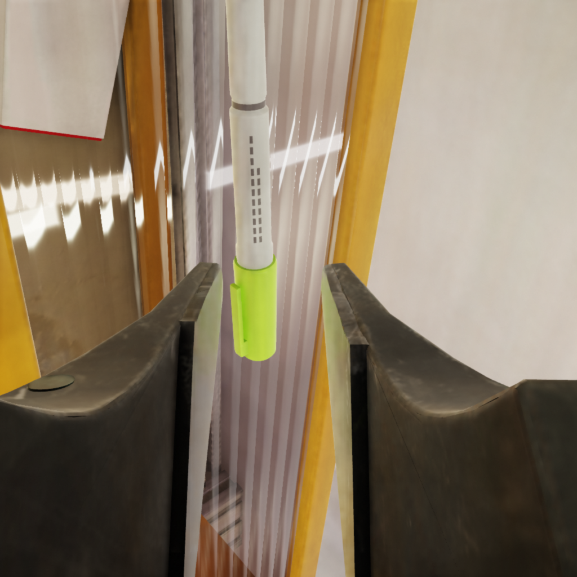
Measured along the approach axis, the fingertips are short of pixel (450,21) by 0.139 meters.
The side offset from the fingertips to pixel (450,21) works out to 0.069 meters to the right.
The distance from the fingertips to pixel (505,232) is 0.153 meters.
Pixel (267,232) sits 0.173 meters from the camera.
